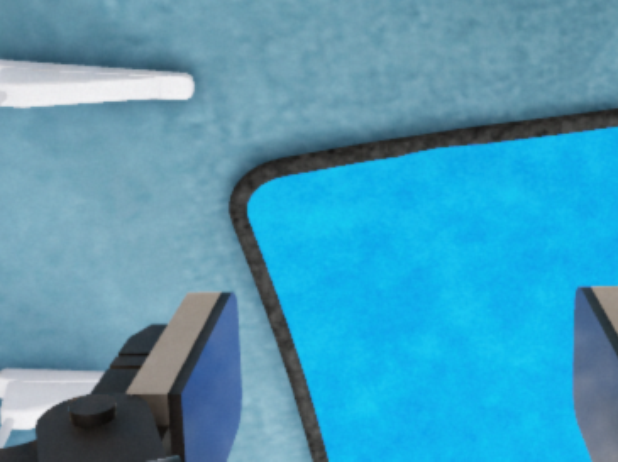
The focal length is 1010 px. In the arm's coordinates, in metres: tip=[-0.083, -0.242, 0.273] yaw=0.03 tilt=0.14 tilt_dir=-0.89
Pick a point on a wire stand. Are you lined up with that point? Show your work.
Wire stand: at (60, 82)
Spot straight below the gripper: (344, 9)
Error right in the image ≈ -0.112 m
Error up in the image ≈ -0.020 m
Image right, in the arm's axes = (cos(yaw), sin(yaw)) = (cos(0.03), sin(0.03)) = (1.000, 0.030)
Image up, in the arm's axes = (-sin(yaw), cos(yaw)) = (-0.030, 1.000)
Move = error right × image right + error up × image up = -0.112 × (1.000, 0.030) + (-0.020) × (-0.030, 1.000) = (-0.111, -0.023) m
Goal = tip + move = (-0.083, -0.242) + (-0.111, -0.023) = (-0.194, -0.265) m
Length of the move = √((-0.111)² + (-0.023)²) = 0.113 m
Lined up (within 0.02 m)? 0.113 ≥ 0.02, so no
